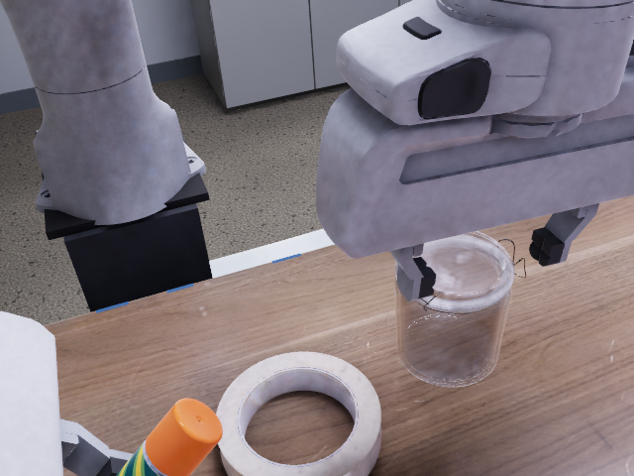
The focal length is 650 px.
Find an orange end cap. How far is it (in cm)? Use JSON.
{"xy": [186, 440], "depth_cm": 28.4}
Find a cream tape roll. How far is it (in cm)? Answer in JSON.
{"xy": [368, 438], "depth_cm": 42.6}
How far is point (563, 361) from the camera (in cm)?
49.8
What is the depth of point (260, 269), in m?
0.61
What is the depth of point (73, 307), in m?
1.87
